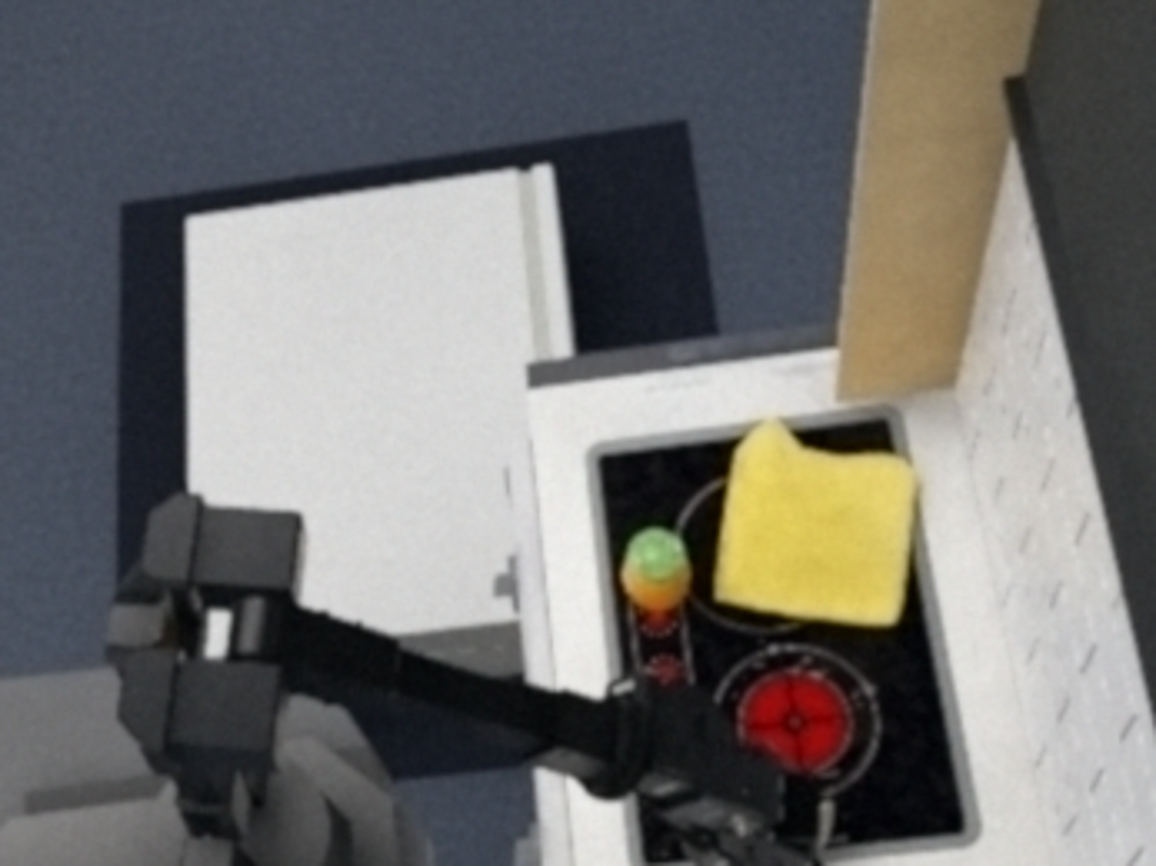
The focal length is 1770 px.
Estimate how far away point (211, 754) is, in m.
0.671
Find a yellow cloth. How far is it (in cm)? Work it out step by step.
Position in the image: (837, 531)
Endpoints: (726, 508), (909, 534)
Apparent size = sqrt((909 - 726)**2 + (534 - 508)**2) = 185 px
Real size ~ 11.1 cm
Depth = focal length * real size / apparent size = 1770 * 11.1 / 185 = 106.2 cm
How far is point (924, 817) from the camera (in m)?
1.014
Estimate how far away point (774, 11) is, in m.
2.241
